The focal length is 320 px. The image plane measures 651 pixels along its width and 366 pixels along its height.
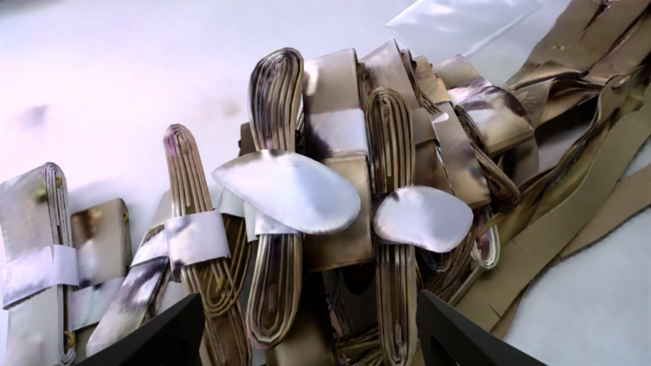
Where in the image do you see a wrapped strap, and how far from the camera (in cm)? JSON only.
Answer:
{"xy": [290, 213], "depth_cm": 18.4}

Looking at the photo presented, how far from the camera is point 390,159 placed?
237 millimetres

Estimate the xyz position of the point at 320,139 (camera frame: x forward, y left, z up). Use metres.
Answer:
(0.243, 0.004, 0.033)

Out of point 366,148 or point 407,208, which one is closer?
point 407,208

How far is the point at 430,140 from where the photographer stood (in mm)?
270

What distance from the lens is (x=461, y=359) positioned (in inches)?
3.19

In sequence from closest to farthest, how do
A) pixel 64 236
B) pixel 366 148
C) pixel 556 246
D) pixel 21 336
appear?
pixel 366 148 < pixel 21 336 < pixel 64 236 < pixel 556 246

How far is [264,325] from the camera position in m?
0.174

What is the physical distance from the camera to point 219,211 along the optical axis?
241mm

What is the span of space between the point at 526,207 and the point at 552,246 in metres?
0.047

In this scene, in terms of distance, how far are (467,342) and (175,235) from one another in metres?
0.197

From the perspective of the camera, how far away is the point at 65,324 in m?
0.264

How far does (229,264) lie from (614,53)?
23.64 inches

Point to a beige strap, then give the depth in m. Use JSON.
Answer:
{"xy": [604, 171], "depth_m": 0.380}

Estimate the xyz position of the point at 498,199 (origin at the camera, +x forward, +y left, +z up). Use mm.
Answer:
(297, -160, -16)

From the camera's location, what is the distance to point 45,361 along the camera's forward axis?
243 mm

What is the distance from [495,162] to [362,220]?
0.211 metres

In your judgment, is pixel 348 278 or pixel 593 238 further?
pixel 593 238

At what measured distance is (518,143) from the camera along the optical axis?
12.57 inches
